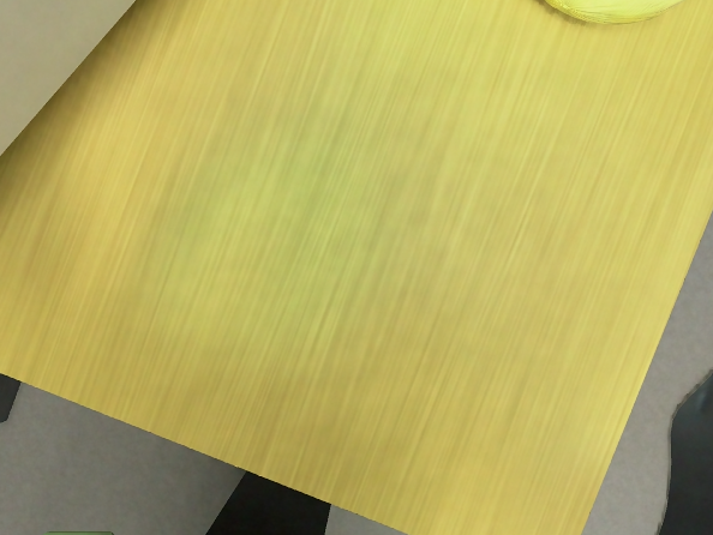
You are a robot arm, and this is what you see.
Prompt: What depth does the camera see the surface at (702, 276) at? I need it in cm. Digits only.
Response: 142.3

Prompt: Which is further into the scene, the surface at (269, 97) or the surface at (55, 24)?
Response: surface at (269, 97)

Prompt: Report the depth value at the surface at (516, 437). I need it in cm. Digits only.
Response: 68.5

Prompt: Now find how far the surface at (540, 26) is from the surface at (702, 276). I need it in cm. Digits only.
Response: 89.5

